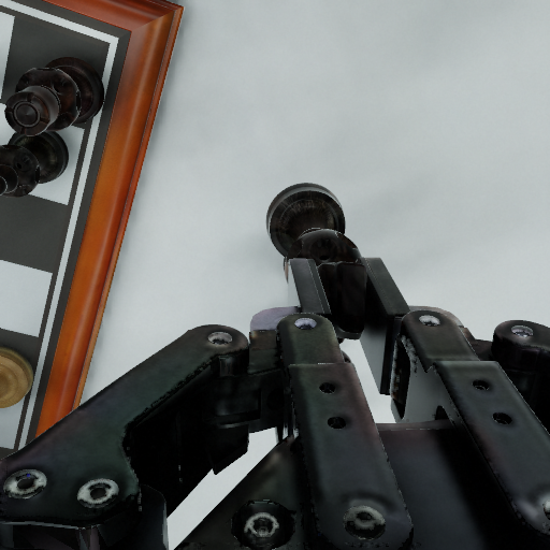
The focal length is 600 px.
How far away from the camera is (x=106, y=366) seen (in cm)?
35.9

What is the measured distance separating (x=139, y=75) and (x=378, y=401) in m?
0.24

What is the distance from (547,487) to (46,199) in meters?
0.27

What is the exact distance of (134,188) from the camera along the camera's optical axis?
307 millimetres

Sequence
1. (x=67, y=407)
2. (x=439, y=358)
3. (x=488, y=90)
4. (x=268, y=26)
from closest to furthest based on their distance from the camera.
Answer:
1. (x=439, y=358)
2. (x=268, y=26)
3. (x=488, y=90)
4. (x=67, y=407)

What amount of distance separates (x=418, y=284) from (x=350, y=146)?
94 mm

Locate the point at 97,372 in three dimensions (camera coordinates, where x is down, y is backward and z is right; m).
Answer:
(0.058, -0.359, -0.107)

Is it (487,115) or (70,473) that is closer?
(70,473)

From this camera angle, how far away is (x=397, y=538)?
71 mm

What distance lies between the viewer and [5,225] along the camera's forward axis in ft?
0.99

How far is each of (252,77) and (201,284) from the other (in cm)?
11.7

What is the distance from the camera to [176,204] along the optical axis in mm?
324

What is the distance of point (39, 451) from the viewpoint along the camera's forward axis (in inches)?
3.47

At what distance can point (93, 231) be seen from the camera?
30.6 cm

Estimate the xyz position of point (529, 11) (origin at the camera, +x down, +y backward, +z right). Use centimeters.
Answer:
(-13.4, -30.4, 12.9)

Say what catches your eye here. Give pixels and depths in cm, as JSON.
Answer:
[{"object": "black rook", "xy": [70, 91], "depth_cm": 23.2}]

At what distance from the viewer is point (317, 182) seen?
327mm

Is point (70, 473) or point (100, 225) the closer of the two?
point (70, 473)
